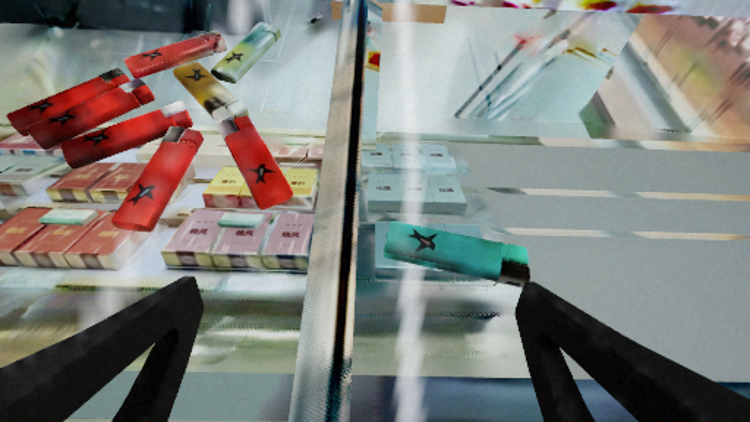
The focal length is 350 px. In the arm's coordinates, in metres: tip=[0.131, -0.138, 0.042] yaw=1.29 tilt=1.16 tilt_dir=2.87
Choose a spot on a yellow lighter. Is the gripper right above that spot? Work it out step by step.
Yellow lighter: pixel (204, 81)
Going straight down, the gripper lands at: (361, 353)
Gap right in the image ~ -0.128 m
Gap up in the image ~ 0.197 m
Image right, in the arm's axes = (cos(yaw), sin(yaw)) = (cos(1.29), sin(1.29)) = (0.277, 0.961)
Image up, in the arm's axes = (-sin(yaw), cos(yaw)) = (-0.961, 0.277)
Move = gap right * image right + gap up * image up = -0.128 * (0.277, 0.961) + 0.197 * (-0.961, 0.277) = (-0.225, -0.068) m
Goal = tip + move = (0.131, -0.138) + (-0.225, -0.068) = (-0.094, -0.206) m
Distance to move = sqrt((-0.225)**2 + (-0.068)**2) = 0.235 m
Lined up (within 0.02 m)? 0.235 >= 0.02, so no
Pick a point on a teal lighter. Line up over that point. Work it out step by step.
Teal lighter: pixel (428, 241)
Going straight down, the gripper lands at: (361, 353)
Gap right in the image ~ 0.036 m
Gap up in the image ~ 0.058 m
Image right, in the arm's axes = (cos(yaw), sin(yaw)) = (cos(1.29), sin(1.29)) = (0.277, 0.961)
Image up, in the arm's axes = (-sin(yaw), cos(yaw)) = (-0.961, 0.277)
Move = gap right * image right + gap up * image up = 0.036 * (0.277, 0.961) + 0.058 * (-0.961, 0.277) = (-0.046, 0.051) m
Goal = tip + move = (0.131, -0.138) + (-0.046, 0.051) = (0.085, -0.087) m
Distance to move = sqrt((-0.046)**2 + 0.051**2) = 0.069 m
Lined up already (within 0.02 m)? 0.069 >= 0.02, so no
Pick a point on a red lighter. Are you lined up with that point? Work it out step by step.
Red lighter: pixel (95, 113)
Going straight down, the gripper lands at: (361, 353)
Gap right in the image ~ -0.193 m
Gap up in the image ~ 0.158 m
Image right, in the arm's axes = (cos(yaw), sin(yaw)) = (cos(1.29), sin(1.29)) = (0.277, 0.961)
Image up, in the arm's axes = (-sin(yaw), cos(yaw)) = (-0.961, 0.277)
Move = gap right * image right + gap up * image up = -0.193 * (0.277, 0.961) + 0.158 * (-0.961, 0.277) = (-0.205, -0.142) m
Goal = tip + move = (0.131, -0.138) + (-0.205, -0.142) = (-0.074, -0.280) m
Distance to move = sqrt((-0.205)**2 + (-0.142)**2) = 0.249 m
Lined up (within 0.02 m)? 0.249 >= 0.02, so no
